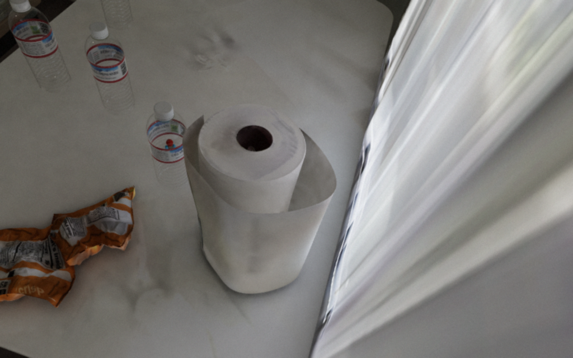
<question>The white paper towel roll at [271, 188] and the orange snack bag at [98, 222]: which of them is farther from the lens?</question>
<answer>The orange snack bag.</answer>
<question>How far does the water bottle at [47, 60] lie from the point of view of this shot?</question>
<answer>0.723 m.</answer>
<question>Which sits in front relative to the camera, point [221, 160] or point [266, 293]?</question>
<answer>Point [221, 160].</answer>
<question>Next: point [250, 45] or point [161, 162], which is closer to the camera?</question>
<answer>Point [161, 162].</answer>
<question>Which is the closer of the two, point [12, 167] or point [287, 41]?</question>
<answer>Point [12, 167].</answer>
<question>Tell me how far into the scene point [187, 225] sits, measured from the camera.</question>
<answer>0.679 m.</answer>
